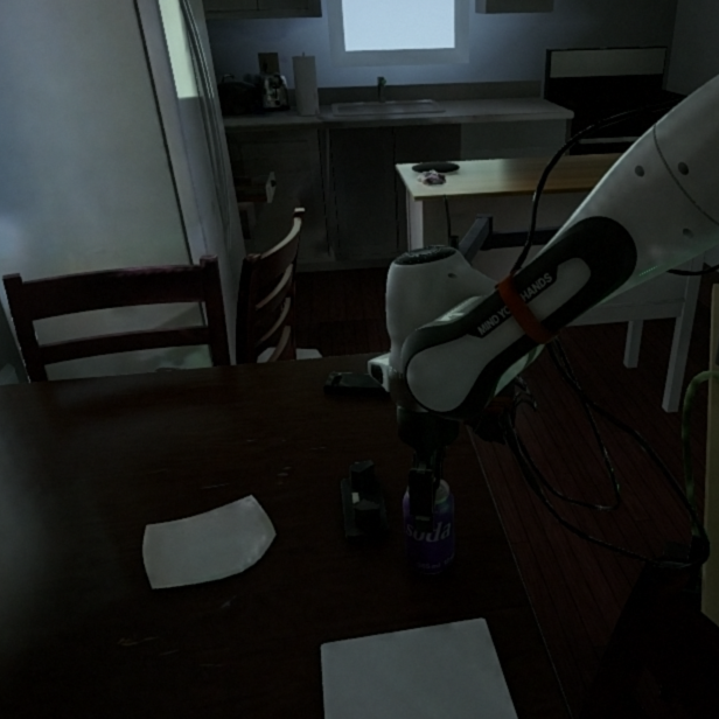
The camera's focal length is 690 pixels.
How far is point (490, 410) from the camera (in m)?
0.778
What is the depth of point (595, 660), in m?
1.702
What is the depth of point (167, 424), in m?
1.268
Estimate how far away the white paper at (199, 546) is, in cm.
91.8
